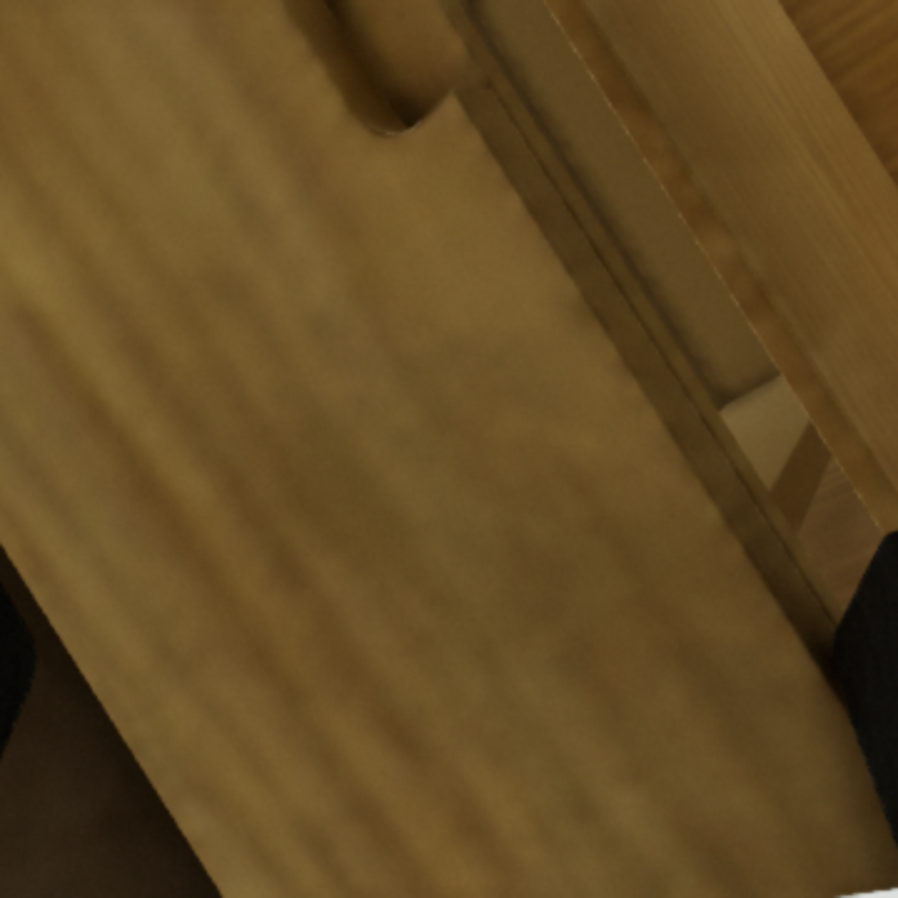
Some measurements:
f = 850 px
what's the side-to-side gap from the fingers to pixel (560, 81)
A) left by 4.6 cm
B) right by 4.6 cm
B)

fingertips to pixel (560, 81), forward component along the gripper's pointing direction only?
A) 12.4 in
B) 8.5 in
A)

